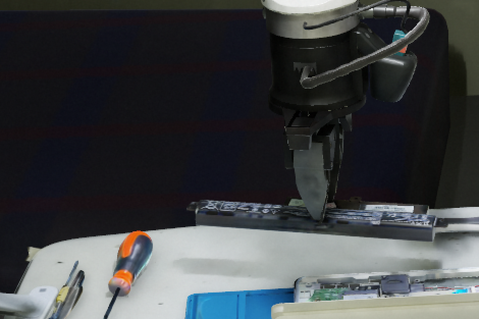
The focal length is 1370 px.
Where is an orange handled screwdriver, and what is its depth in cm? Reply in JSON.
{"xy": [129, 264], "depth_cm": 121.1}
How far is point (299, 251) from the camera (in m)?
1.25
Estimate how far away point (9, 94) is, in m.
2.23
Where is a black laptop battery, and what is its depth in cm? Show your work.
Position in the image: (218, 212)
Edge pixels: (188, 205), (448, 223)
Size in the image = sqrt((448 - 188)^2 + (223 - 205)^2) = 261 px
True size: about 22.5 cm
Depth = focal length * true size / size in the image = 1370 * 22.5 / 261 = 118.1 cm
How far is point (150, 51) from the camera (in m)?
2.35
